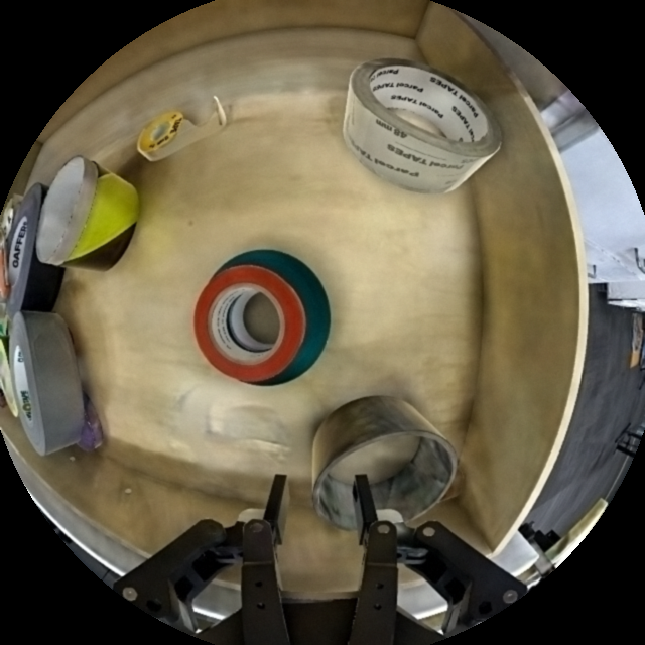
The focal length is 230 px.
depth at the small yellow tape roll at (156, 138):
121mm.
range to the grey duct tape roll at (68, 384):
107mm.
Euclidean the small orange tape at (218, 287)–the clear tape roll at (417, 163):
123mm.
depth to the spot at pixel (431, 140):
83mm.
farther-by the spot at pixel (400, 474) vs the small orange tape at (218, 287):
45mm.
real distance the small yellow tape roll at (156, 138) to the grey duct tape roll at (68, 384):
223mm.
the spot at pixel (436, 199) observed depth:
134mm.
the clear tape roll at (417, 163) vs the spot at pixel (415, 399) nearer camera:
The clear tape roll at (417, 163).
